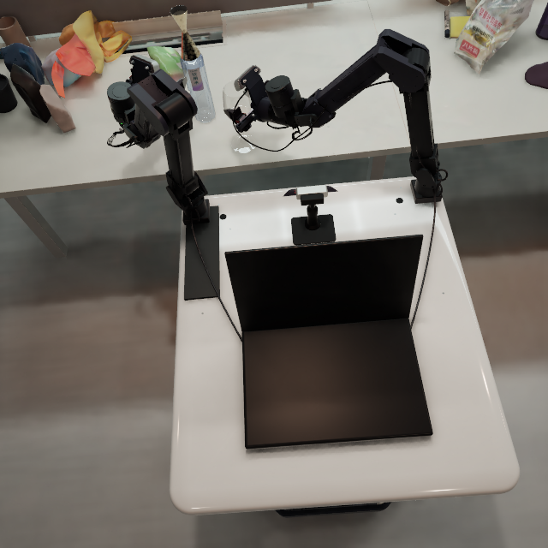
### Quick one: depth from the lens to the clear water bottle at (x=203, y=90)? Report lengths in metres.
1.40 m

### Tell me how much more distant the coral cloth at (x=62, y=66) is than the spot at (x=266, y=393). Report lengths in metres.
0.52 m

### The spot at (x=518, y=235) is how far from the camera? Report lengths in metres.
2.09 m

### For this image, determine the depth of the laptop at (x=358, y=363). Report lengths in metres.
1.07 m

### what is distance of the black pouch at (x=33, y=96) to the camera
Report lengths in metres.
1.46 m

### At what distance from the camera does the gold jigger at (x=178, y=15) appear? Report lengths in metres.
1.21 m

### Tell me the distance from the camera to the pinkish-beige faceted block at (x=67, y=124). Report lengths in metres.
1.50 m

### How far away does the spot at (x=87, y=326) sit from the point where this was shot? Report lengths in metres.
2.02 m

